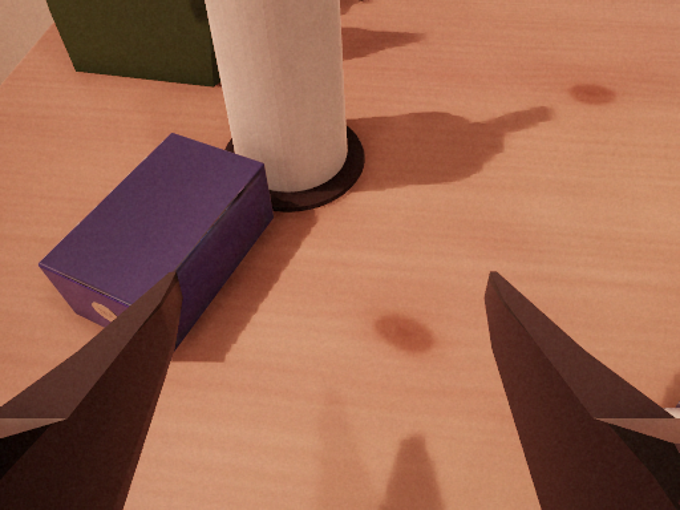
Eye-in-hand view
Quick one: depth of the small dark blue box near x=189, y=213 (centimetres)?
26.8 cm.
Camera distance of the coaster near x=356, y=150 (centimetres)?
35.3 cm.
Find the depth of the spot at x=457, y=210. Report lengths in centimetres.
32.5 cm.
Please compute the straight-line distance between the coaster near x=356, y=150 and the small dark blue box near x=189, y=213. Report lengths in centimetres.
13.0 cm.
Which is closest to the camera between the spot at x=655, y=79 and the spot at x=218, y=364?
The spot at x=218, y=364.
Could you check which is nearer to the camera, the spot at x=505, y=264 or the spot at x=674, y=39?
The spot at x=505, y=264.
Which of the spot at x=393, y=296 and the spot at x=397, y=152 is at the front, depth-wise?
The spot at x=393, y=296.
